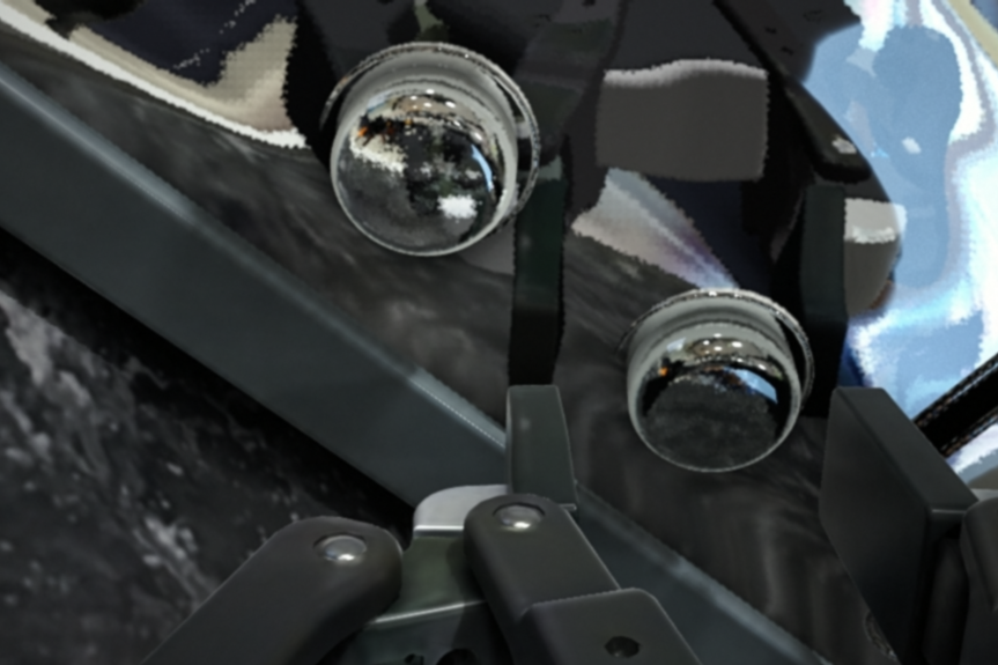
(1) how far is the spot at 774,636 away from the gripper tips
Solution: around 52mm
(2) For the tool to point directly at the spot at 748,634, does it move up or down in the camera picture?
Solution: down
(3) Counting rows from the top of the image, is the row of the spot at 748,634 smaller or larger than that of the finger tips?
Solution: larger
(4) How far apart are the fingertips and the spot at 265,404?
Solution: around 65mm
